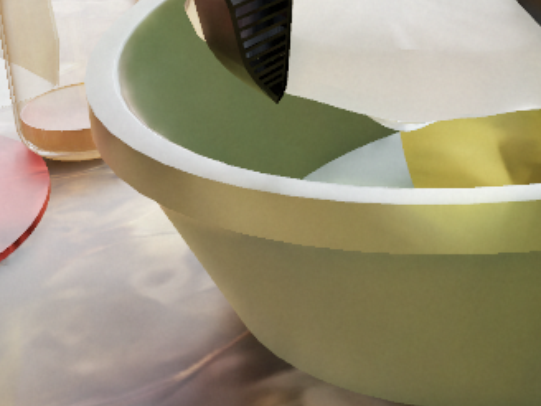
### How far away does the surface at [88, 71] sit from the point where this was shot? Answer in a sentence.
It's about 0.542 m away.

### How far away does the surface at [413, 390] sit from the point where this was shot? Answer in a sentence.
It's about 0.484 m away.

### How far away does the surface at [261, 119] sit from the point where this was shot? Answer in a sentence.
It's about 0.626 m away.

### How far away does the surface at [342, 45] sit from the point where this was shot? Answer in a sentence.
It's about 0.481 m away.

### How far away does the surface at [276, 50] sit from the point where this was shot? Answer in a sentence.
It's about 0.475 m away.

